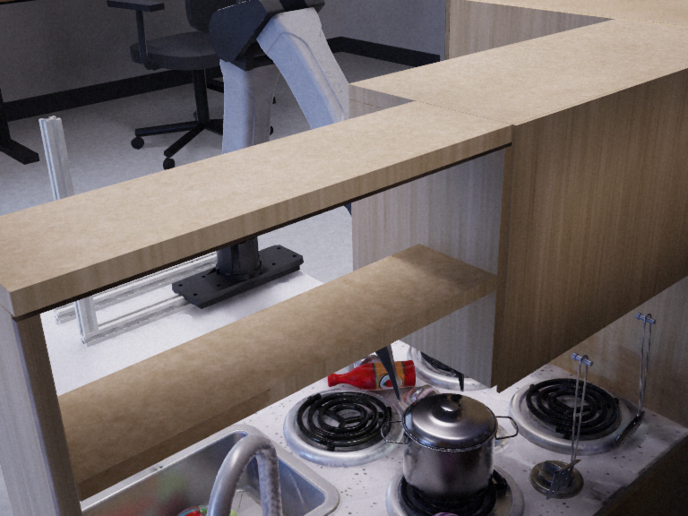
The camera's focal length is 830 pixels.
[INFO] true distance the hanging utensil @ (x=571, y=467) to point (x=675, y=303): 23 centimeters.
[INFO] farther of the silver cookware @ (x=463, y=424) and point (x=435, y=374): Point (x=435, y=374).
[INFO] the hanging slotted spoon @ (x=632, y=428) depth (from camera): 83 centimeters.
[INFO] the silver pot @ (x=447, y=478)-the tap spout @ (x=270, y=502) closer to camera: The tap spout.
[INFO] the hanging utensil @ (x=571, y=467) depth: 78 centimeters.
[INFO] point (x=497, y=337) camera depth: 60 centimeters.
